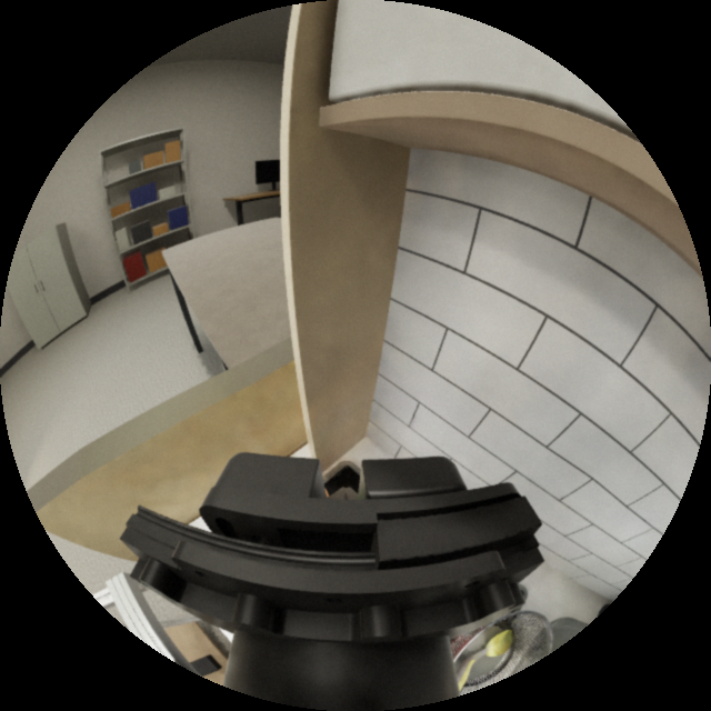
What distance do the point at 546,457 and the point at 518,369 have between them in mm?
71

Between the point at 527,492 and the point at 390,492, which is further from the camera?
the point at 527,492

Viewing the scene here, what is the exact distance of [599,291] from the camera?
68 mm

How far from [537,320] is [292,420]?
0.716 feet

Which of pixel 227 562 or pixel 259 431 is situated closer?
pixel 227 562

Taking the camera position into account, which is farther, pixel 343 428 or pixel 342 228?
pixel 343 428

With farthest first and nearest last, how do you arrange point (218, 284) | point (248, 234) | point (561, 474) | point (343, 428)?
point (248, 234), point (218, 284), point (343, 428), point (561, 474)

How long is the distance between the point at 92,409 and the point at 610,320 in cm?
199.1

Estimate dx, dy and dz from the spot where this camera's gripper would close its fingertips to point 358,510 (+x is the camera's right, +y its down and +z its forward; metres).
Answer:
(0.007, -0.064, -0.108)

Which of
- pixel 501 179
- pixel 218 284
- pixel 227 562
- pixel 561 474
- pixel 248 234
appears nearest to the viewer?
pixel 227 562

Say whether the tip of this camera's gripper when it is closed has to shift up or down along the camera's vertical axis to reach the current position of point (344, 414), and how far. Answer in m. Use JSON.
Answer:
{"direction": "up", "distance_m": 0.037}

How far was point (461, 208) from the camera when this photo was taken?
10.1 cm

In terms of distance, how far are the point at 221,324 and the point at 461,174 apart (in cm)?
47.2

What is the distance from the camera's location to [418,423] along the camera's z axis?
206mm

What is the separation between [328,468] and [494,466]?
172 mm

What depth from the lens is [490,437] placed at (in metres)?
0.15

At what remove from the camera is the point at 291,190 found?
0.243 feet

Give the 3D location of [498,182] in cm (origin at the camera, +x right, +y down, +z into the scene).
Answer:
(6.6, -8.0, 8.0)

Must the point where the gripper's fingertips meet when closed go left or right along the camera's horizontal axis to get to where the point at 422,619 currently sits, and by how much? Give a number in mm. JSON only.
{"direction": "right", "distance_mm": 17}

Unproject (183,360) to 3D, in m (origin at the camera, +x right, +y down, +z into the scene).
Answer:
(-1.076, 0.031, 1.280)

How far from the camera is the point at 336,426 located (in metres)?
0.21

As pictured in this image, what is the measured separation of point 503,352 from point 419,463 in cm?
10.7

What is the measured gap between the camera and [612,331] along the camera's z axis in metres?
0.07

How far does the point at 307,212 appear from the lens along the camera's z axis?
3.34 inches

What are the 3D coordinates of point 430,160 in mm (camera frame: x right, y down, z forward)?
(39, -102, 96)

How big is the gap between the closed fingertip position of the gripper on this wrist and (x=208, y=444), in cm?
11.2

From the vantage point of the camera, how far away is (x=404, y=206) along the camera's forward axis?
0.400 feet
